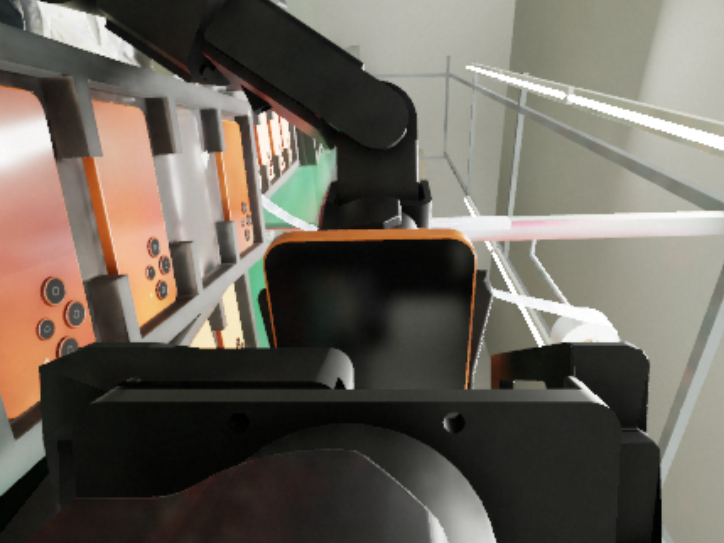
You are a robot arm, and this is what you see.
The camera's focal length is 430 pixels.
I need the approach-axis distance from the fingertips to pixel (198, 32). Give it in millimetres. Around 128 mm to go.
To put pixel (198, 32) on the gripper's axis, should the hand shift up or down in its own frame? Move up.
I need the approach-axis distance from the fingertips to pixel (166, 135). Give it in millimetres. Around 215 mm to go.
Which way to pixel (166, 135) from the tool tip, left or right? Pretty sure it's left.
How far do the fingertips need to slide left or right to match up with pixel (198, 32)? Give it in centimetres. Something like 12.5 cm to the left.
